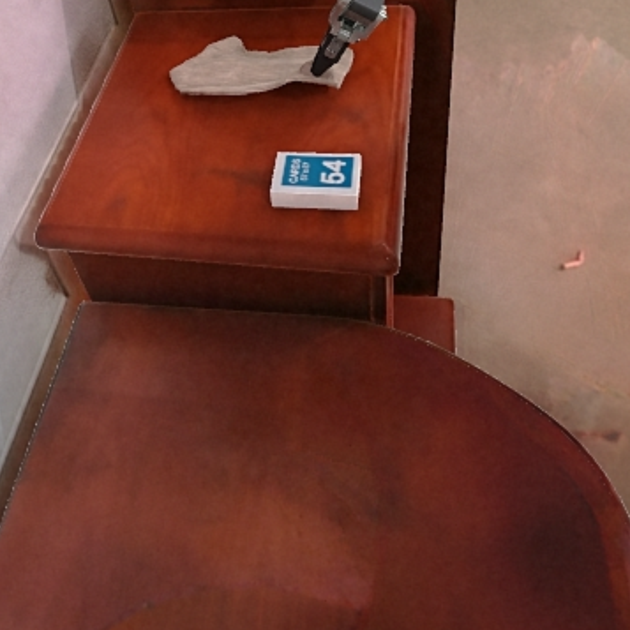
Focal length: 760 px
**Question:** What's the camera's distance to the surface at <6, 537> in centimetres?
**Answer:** 67.0

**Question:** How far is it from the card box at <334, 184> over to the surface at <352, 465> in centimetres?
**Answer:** 24.7

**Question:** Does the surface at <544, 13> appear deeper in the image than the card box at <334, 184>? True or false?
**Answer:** True.

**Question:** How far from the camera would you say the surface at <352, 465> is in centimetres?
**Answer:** 69.9

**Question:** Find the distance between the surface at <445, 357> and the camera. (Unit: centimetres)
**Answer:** 75.8

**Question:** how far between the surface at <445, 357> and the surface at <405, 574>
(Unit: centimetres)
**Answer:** 20.6

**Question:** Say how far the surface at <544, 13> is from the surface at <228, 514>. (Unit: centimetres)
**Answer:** 202.7

